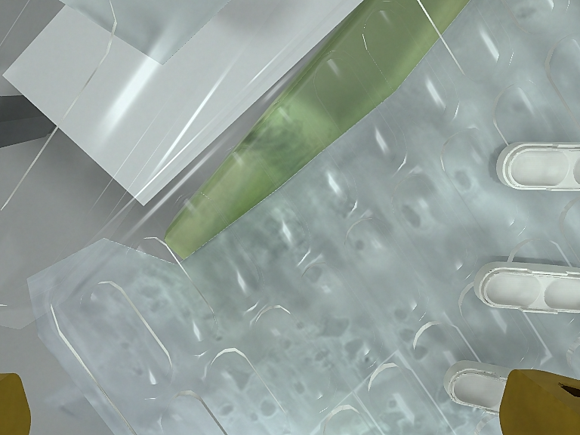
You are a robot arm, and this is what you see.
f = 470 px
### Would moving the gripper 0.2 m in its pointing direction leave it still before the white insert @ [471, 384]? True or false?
False.

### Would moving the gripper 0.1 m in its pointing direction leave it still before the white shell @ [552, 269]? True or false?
True.

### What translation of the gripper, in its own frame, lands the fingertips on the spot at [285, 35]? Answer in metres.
0.009 m to the right; 0.048 m up; 0.200 m forward.

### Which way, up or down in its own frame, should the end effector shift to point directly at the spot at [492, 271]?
Down.

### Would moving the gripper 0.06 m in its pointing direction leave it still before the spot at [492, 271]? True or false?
True.

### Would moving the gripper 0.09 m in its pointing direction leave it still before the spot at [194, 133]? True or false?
True.

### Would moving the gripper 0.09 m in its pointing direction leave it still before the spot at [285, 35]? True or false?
True.

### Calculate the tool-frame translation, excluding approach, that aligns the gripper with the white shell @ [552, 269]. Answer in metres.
0.148 m to the right; 0.064 m down.

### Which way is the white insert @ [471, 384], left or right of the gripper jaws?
Right.

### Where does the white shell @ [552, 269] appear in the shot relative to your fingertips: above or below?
Above.

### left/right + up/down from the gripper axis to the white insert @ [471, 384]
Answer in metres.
0.110 m to the right; 0.130 m down.

